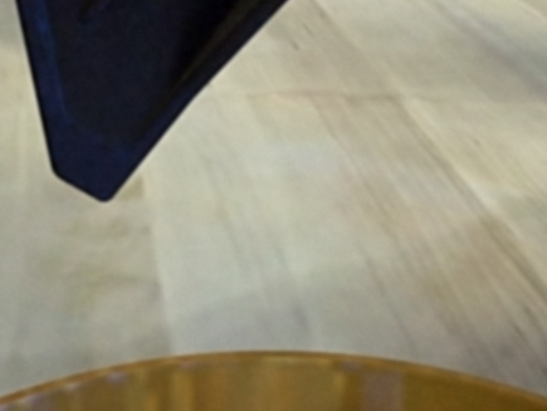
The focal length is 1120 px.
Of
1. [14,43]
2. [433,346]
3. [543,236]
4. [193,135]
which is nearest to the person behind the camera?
[433,346]

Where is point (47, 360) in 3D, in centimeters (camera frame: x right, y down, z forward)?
(-6.9, 4.7, 34.3)

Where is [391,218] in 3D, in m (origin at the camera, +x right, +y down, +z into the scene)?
(0.047, 0.005, 0.446)

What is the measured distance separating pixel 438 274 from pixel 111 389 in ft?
0.836

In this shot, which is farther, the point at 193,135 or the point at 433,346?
the point at 193,135

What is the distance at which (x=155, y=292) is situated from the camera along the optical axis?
1.259 ft

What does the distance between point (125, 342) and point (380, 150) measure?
7.70 inches

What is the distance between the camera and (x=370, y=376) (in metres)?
0.169

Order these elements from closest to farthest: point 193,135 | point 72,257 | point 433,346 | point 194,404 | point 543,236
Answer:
point 194,404 < point 433,346 < point 72,257 < point 543,236 < point 193,135

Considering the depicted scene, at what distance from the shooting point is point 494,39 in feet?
2.242

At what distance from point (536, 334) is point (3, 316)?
17.4cm

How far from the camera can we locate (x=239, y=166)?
1.595 feet

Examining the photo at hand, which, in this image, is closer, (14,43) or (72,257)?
(72,257)

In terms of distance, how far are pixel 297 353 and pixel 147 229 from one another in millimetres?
263

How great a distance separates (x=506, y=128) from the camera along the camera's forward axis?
0.543m

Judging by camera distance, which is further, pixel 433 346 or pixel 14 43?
pixel 14 43

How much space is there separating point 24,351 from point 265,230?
0.117m

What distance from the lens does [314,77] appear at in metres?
0.602

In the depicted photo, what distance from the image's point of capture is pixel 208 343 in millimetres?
356

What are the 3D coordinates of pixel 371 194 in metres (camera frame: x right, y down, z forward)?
(0.041, -0.005, 0.466)

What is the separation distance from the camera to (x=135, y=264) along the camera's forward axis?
401mm

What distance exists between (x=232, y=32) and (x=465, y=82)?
0.433m

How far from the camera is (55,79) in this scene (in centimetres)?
19.6
